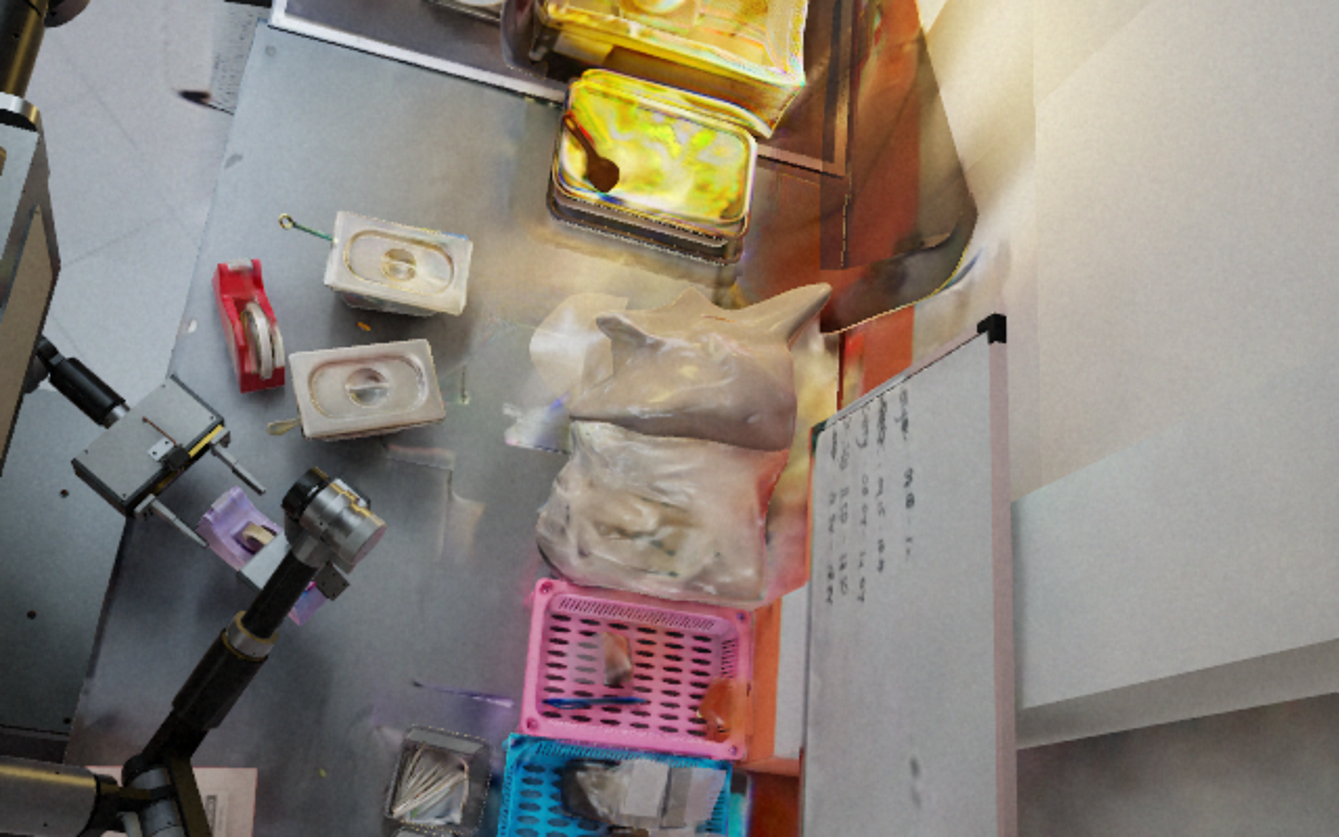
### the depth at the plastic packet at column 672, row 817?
The camera sees the plastic packet at column 672, row 817 at a depth of 1.71 m.

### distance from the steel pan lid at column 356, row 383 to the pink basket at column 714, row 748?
Taking depth into account, the steel pan lid at column 356, row 383 and the pink basket at column 714, row 748 are 0.65 m apart.

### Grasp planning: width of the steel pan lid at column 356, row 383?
To fit around the steel pan lid at column 356, row 383, the fingers should spread 0.11 m.

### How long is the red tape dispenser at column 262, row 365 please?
The length of the red tape dispenser at column 262, row 365 is about 0.17 m.

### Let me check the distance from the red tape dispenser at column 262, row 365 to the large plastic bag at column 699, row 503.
The vector from the red tape dispenser at column 262, row 365 to the large plastic bag at column 699, row 503 has a length of 0.58 m.

